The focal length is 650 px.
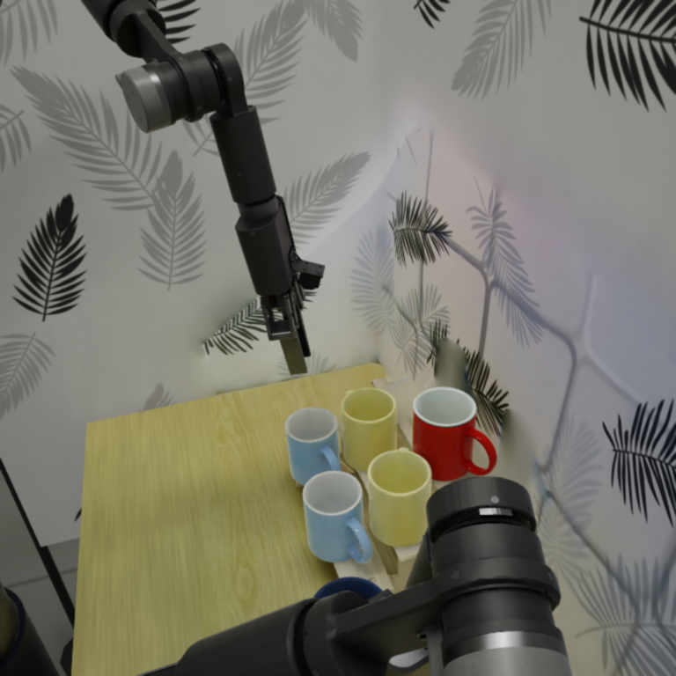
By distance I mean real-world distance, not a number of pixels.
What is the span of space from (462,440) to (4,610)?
602mm

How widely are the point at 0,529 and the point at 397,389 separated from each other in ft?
5.22

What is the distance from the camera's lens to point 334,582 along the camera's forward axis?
2.137 ft

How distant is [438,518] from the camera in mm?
331

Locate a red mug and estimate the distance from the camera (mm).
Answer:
(437, 420), 887 mm

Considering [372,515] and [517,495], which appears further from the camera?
[372,515]

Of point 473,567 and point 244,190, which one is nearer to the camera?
point 473,567

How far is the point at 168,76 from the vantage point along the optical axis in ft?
1.91

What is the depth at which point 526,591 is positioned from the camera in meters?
0.30

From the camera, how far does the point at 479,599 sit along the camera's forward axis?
29.4 centimetres

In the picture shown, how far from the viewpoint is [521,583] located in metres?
0.29

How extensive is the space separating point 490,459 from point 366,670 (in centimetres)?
47.9

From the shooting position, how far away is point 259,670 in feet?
1.19

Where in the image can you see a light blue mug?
[315, 431]

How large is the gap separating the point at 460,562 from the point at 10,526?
2075 millimetres

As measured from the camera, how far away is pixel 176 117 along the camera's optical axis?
1.982ft

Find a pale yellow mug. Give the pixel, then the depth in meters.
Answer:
(406, 490), 0.879 meters

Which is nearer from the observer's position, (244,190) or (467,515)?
(467,515)

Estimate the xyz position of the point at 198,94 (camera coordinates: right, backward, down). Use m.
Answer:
(-0.127, -0.592, -0.222)

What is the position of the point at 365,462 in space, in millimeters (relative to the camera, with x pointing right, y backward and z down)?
(40, -936, 179)
